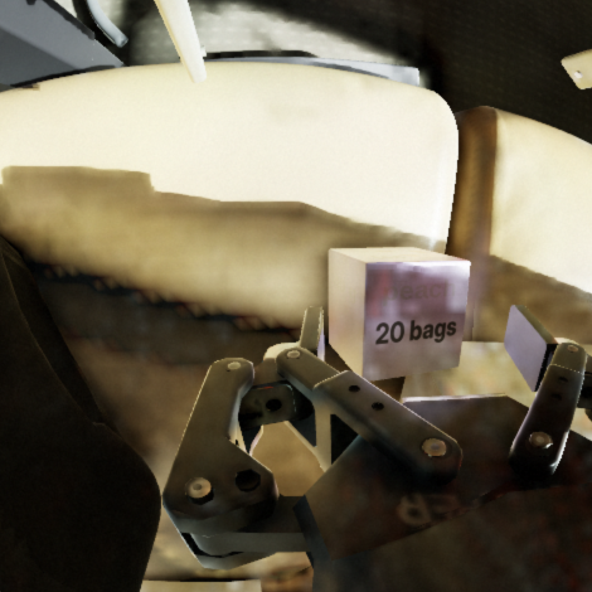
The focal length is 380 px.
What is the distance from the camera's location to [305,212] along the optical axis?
0.651ft

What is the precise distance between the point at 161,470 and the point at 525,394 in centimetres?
22.9

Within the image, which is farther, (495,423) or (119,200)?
(119,200)

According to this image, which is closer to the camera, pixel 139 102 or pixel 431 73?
pixel 139 102

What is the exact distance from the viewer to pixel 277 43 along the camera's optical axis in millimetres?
566

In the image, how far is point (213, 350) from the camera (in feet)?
0.67

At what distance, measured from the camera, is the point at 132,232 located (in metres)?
0.19

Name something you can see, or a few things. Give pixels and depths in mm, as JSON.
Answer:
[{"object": "small pink box", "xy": [388, 326], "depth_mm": 160}]

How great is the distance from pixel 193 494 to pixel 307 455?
212 mm

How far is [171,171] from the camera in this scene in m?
0.19

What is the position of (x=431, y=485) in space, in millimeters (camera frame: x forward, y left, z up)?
(65, -27, -38)

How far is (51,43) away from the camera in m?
0.21

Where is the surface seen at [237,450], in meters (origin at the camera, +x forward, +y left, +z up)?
(0.080, 0.014, -0.035)

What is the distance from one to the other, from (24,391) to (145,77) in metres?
0.17

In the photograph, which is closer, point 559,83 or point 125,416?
point 125,416

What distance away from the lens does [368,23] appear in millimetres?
566

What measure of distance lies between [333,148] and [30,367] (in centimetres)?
18.4

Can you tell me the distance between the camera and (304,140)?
0.19 m
